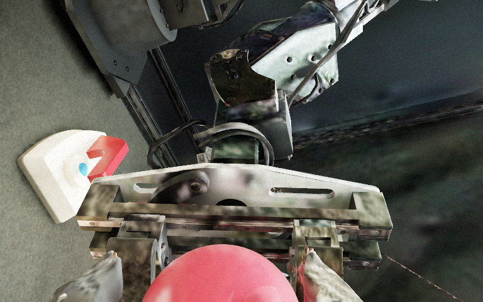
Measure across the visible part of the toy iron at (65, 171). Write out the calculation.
True span ≈ 10.3 cm
Endpoints: (35, 191), (120, 138)
Span in the image = sqrt((120 - 35)^2 + (191 - 138)^2) = 100 px
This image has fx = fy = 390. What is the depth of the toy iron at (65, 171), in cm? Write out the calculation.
Depth = focal length * true span / span in the image = 390 * 10.3 / 100 = 40.2 cm
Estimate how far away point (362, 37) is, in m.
0.739
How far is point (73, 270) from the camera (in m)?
0.420
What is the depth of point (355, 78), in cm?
79.3
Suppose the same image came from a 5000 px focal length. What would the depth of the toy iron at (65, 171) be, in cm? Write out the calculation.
Depth = focal length * true span / span in the image = 5000 * 10.3 / 100 = 515.0 cm
